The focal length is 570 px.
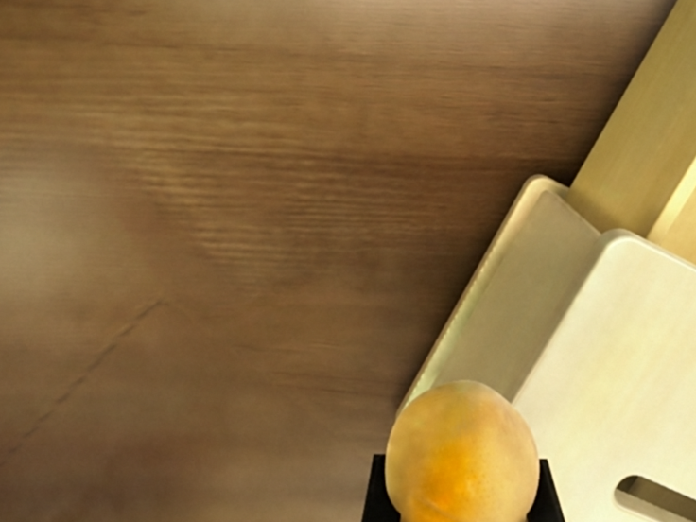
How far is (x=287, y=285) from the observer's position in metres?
0.289

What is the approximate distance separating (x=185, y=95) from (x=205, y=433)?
0.173 m

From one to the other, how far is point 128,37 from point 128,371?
0.532ft

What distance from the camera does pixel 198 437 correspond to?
0.323 metres

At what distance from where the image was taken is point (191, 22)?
25.3 cm

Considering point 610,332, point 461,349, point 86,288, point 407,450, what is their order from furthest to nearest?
point 86,288 → point 461,349 → point 610,332 → point 407,450

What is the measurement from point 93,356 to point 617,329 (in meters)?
0.255

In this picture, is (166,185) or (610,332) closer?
(610,332)

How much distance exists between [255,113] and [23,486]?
0.777 ft

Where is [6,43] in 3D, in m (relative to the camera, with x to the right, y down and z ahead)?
(-0.144, -0.095, 0.265)

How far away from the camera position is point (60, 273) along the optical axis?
0.300 meters

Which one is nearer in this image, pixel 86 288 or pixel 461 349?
pixel 461 349

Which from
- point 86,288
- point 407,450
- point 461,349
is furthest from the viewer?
point 86,288

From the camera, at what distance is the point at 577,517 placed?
0.606 ft

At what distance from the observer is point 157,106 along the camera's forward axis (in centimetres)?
26.7

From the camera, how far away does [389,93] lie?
0.253 m

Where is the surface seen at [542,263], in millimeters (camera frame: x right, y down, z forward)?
(76, 1, 213)

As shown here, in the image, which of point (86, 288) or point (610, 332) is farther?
point (86, 288)

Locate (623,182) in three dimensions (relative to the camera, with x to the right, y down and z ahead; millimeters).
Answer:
(103, -29, 196)

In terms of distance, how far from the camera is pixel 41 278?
30.1 cm

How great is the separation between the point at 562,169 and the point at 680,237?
0.207 feet

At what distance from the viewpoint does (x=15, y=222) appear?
29.3 cm

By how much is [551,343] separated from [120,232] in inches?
8.29
